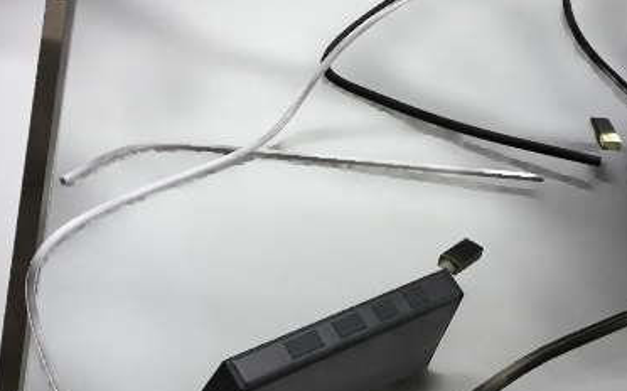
Question: What's the range from the camera to the spot at x=385, y=275 (inches)? Tell me briefly.
Answer: Approximately 22.3 inches.

Question: The spot at x=36, y=223 further away than the small hub seen at x=418, y=317? Answer yes or no.
Answer: yes

Question: Range to the spot at x=75, y=297 (inches)? Tell me briefly.
Answer: Close to 20.3 inches.

Question: how far between the spot at x=100, y=368 and the small hub seen at x=418, y=317
(in inches) Tell me briefly.
Answer: ~4.4 inches

Question: What distance is the spot at x=17, y=17 from the camera at (inches)? Tell me briefly.
Answer: 26.6 inches, roughly.

